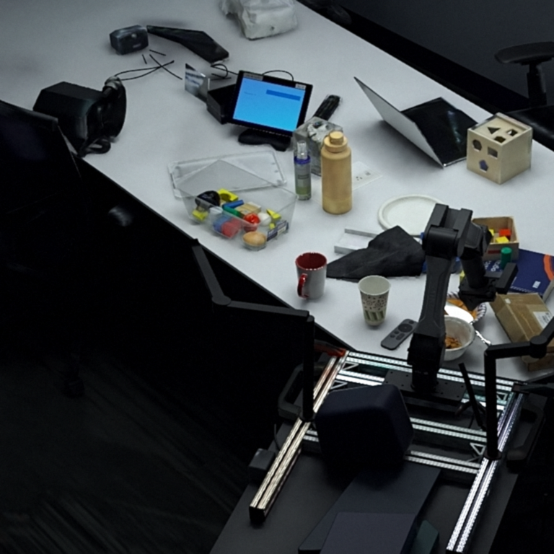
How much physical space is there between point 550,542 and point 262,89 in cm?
165.8

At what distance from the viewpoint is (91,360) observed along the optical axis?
5752mm

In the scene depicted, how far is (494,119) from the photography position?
5199 mm

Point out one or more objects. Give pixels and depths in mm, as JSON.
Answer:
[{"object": "silver laptop", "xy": [447, 137], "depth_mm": 5354}, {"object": "wooden shape sorter cube", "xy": [483, 157], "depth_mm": 5141}, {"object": "dark grey towel", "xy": [397, 257], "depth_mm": 4749}, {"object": "dark rounded box", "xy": [383, 425], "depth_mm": 3876}, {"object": "dark green block", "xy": [421, 546], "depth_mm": 3739}, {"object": "small black box", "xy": [133, 43], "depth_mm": 5892}]

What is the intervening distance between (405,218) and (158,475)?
1.117 meters

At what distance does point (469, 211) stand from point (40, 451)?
1.938 m

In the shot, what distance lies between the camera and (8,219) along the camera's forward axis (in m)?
5.330

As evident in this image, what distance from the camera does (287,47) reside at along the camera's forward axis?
19.377ft

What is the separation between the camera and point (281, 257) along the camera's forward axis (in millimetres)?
4879

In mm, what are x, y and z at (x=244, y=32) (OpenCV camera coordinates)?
(-113, -862, 5967)

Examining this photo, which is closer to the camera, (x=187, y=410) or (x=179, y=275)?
(x=187, y=410)

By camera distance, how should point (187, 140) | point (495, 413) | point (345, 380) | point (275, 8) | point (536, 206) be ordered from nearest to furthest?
point (495, 413), point (345, 380), point (536, 206), point (187, 140), point (275, 8)

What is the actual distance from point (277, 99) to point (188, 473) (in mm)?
1203

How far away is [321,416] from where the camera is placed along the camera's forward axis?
3.937m

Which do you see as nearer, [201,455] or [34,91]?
[201,455]

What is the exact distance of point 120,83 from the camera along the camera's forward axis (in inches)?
211.48

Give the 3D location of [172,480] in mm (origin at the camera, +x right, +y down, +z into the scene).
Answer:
(-323, 629, 5247)

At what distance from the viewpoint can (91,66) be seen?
5848mm
